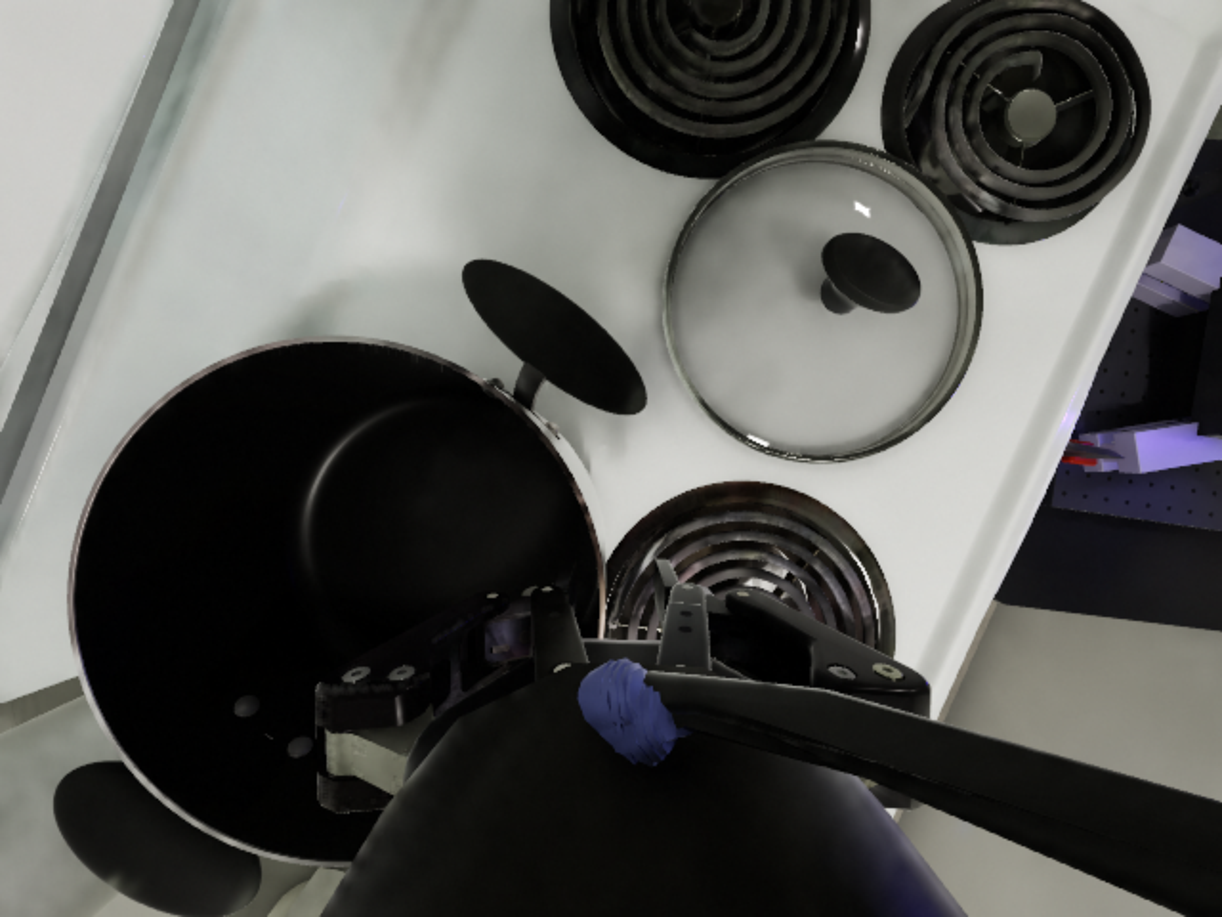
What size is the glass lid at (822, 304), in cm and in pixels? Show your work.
Physical size ≈ 23.2 cm
Edges: (822, 139), (822, 464)
Apparent size = 464 - 139 = 325 px
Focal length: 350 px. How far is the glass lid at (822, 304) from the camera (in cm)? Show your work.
Depth = focal length · physical size / apparent size = 350 · 23.2 / 325 = 25.0 cm
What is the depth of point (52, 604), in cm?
19.5
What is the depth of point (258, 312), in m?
0.23
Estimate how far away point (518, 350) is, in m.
0.16
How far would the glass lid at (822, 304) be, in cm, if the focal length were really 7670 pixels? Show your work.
Depth = focal length · physical size / apparent size = 7670 · 23.2 / 325 = 547.5 cm
